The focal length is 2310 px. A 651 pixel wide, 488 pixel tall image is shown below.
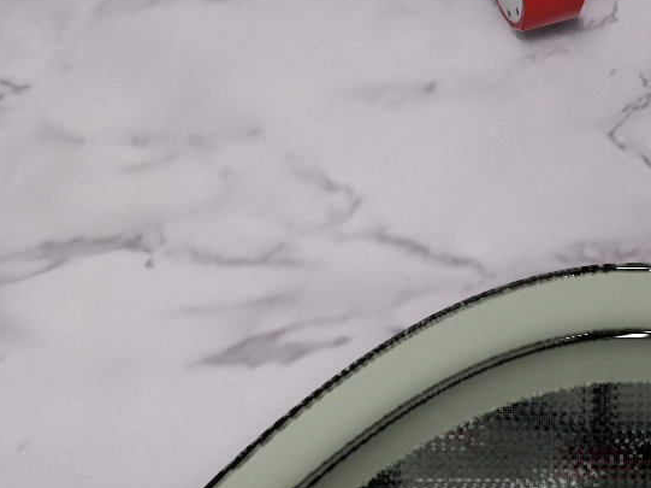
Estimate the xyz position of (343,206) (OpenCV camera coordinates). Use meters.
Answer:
(0.005, -0.010, 0.592)

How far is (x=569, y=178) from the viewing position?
0.593 metres

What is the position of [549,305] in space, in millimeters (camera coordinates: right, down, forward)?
(53, 14, 541)

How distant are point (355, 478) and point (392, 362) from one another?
0.028 m

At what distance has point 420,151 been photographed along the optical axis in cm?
60.6

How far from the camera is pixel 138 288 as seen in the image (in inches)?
22.61

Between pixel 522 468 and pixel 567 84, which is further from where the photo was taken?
pixel 567 84

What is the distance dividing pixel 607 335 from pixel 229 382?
90 mm

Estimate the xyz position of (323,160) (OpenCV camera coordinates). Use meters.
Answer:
(-0.001, -0.022, 0.606)

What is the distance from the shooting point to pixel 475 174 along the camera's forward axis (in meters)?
0.597

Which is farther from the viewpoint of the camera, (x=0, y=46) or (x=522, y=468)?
(x=0, y=46)

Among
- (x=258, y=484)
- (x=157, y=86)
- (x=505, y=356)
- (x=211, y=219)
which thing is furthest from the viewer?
(x=157, y=86)

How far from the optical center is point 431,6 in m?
0.653

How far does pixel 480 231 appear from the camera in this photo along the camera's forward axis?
58.0 centimetres

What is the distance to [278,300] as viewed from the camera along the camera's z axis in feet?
1.860

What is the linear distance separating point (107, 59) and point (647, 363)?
191 millimetres

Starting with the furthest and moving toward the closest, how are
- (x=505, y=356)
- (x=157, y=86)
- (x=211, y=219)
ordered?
(x=157, y=86), (x=211, y=219), (x=505, y=356)

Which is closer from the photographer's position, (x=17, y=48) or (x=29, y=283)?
(x=29, y=283)

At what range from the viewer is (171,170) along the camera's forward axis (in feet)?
1.994

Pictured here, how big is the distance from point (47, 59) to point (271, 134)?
7.5 centimetres

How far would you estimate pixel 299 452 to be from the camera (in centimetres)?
51.5

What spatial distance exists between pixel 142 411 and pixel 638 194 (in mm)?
140

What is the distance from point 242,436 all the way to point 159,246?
7.2 cm
